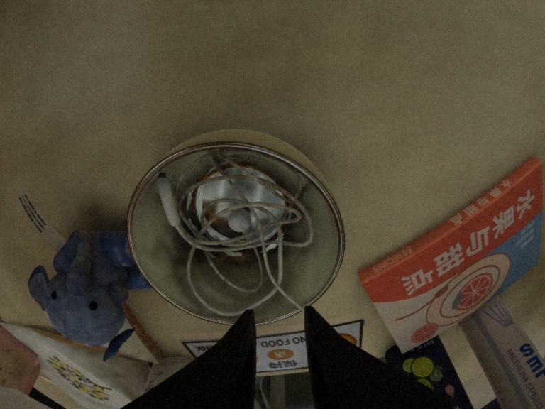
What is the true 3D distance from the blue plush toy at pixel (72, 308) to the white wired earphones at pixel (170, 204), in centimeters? Approximately 10.7 cm.
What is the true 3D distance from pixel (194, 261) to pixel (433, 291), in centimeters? Approximately 21.4 cm.
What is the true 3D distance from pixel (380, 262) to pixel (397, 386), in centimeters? Approximately 17.7 cm.
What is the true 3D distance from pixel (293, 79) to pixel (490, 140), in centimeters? Approximately 16.7 cm.
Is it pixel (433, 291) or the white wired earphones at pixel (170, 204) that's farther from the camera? Pixel (433, 291).
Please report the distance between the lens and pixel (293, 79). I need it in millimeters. Approximately 148 mm.
